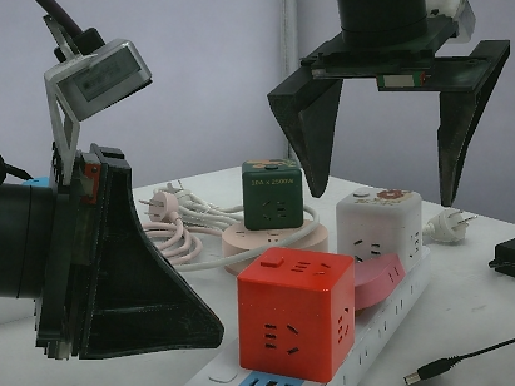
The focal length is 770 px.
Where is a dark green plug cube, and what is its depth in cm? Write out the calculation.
Location: (262, 207)
Edges: (271, 159), (274, 229)
Span in pixels = √((274 − 271)² + (229 − 159)²) = 70 px
True span ≈ 7.2 cm
Distance from the camera = focal length × true span ÷ span in pixels = 770 × 7.2 ÷ 70 = 79.2 cm
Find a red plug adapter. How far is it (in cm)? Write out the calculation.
Location: (290, 315)
Edges: (295, 249), (295, 378)
Span in pixels = 378 − 249 = 129 px
True span ≈ 8.2 cm
Distance from the camera = focal length × true span ÷ span in pixels = 770 × 8.2 ÷ 129 = 48.9 cm
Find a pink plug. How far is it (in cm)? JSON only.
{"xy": [372, 271], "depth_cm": 53.8}
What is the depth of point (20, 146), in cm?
98.0
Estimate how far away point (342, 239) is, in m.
0.61
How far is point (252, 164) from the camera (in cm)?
75.4
